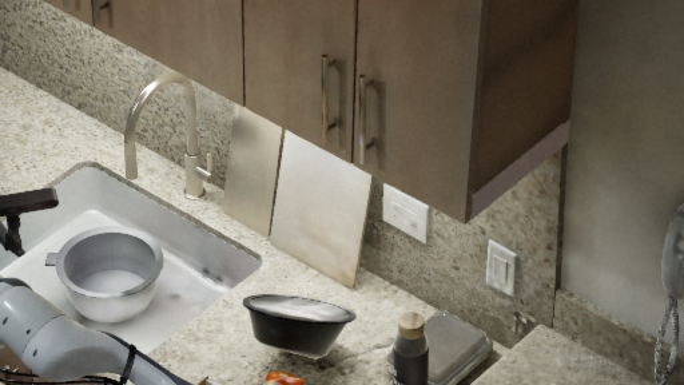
(1) will need to grip the pot at column 123, row 262, how wide is it
(A) 0.12 meters
(B) 0.23 meters
Solution: B
(2) Estimate the black bowl at column 307, row 316's real width, not how big it looks in the image.
(A) 0.12 meters
(B) 0.46 meters
(C) 0.19 meters
(D) 0.30 meters
Solution: C
(3) Tell me how far into the scene the black bowl at column 307, row 316 sits, measured from the camera.
(A) 1.87 meters
(B) 4.93 meters
(C) 3.04 meters
Solution: B
(4) Please estimate how far the black bowl at column 307, row 316 lies from the cabinet door at column 310, row 42.
(A) 0.67 meters
(B) 0.41 meters
Solution: A
